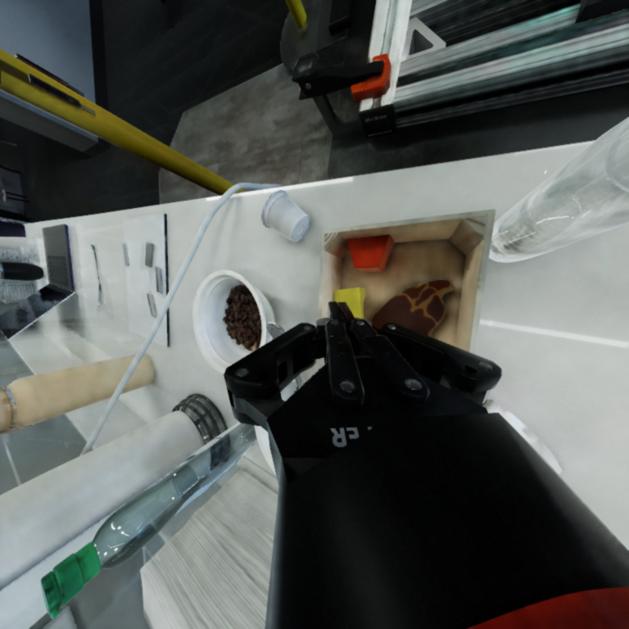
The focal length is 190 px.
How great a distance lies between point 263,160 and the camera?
1321 millimetres

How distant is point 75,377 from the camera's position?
0.403 metres

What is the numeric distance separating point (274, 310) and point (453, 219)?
0.792 ft

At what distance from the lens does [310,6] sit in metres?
1.022

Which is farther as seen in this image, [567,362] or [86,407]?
[86,407]

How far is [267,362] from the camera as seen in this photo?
0.090 metres

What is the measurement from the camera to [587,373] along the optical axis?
0.528 feet

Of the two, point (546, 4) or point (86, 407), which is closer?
point (546, 4)

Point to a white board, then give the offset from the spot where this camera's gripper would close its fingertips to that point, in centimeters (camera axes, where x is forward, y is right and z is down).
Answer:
(151, 242), offset (27.8, -39.5, -16.4)

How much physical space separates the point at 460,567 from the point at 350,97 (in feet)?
1.322

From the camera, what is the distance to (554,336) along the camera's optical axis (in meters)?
0.167

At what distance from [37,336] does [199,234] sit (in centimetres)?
156.3

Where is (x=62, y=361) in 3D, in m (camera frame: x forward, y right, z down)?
(0.846, -1.096, 0.205)

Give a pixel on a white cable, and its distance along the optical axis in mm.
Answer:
[130, 368], 306 mm

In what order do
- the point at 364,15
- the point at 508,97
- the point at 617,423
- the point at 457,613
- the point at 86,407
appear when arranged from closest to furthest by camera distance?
the point at 457,613 → the point at 617,423 → the point at 508,97 → the point at 364,15 → the point at 86,407

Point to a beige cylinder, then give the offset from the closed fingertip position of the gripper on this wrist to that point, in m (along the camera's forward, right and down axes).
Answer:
[47,396], offset (0.194, -0.521, 0.157)

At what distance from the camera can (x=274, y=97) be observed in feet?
4.047

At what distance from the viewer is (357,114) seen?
0.260m

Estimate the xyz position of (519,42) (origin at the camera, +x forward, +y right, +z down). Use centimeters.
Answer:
(16.3, 17.1, -22.8)

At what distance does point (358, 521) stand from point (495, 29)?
39.6 cm
